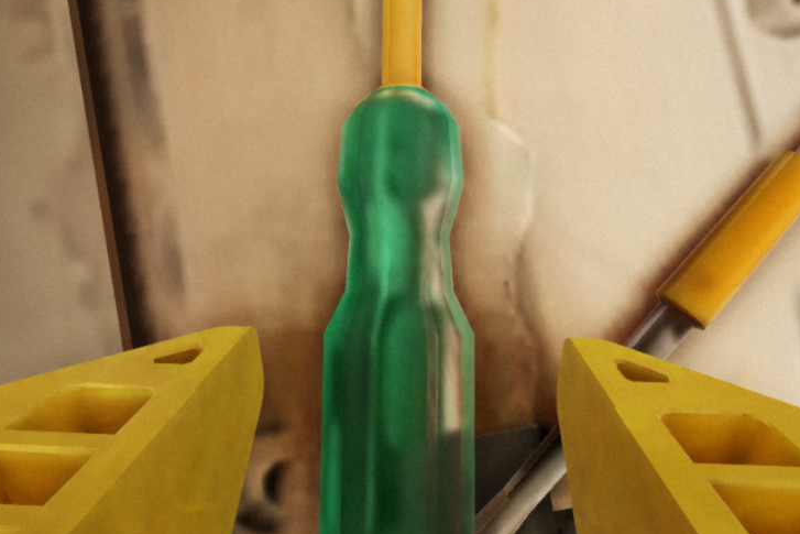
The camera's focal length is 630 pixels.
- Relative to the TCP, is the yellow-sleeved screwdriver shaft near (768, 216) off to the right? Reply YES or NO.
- YES
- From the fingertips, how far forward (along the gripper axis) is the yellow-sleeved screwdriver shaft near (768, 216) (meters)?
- approx. 0.029 m
